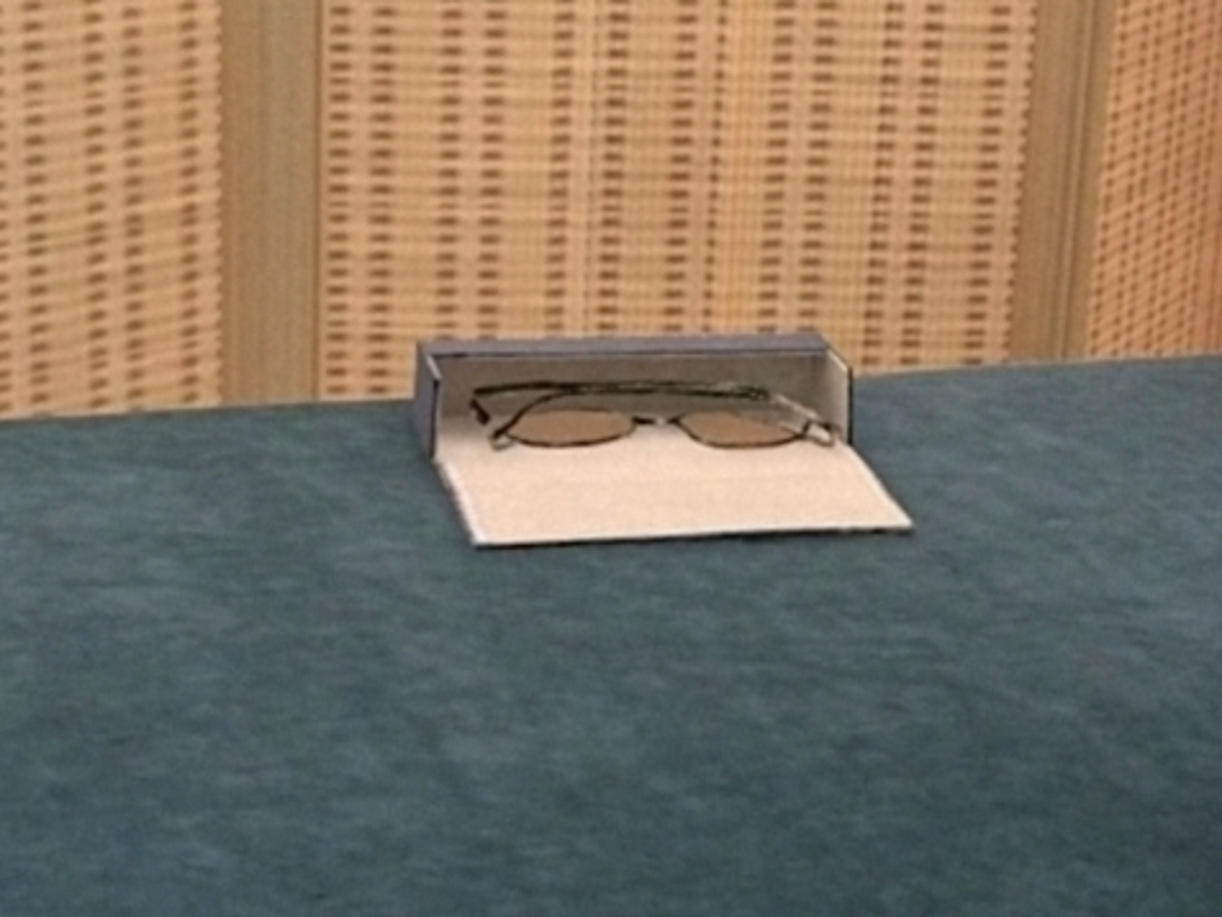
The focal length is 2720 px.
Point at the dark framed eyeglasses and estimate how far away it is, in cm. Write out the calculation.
Position in the image: (589, 435)
Endpoints: (474, 416), (813, 413)
Span in the image = √((813 − 474)² + (416 − 413)²) = 339 px
True span ≈ 13.0 cm
Depth = focal length × true span / span in the image = 2720 × 13.0 / 339 = 104.3 cm
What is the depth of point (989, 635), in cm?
87.8
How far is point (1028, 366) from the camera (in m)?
1.174
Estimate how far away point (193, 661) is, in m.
0.826
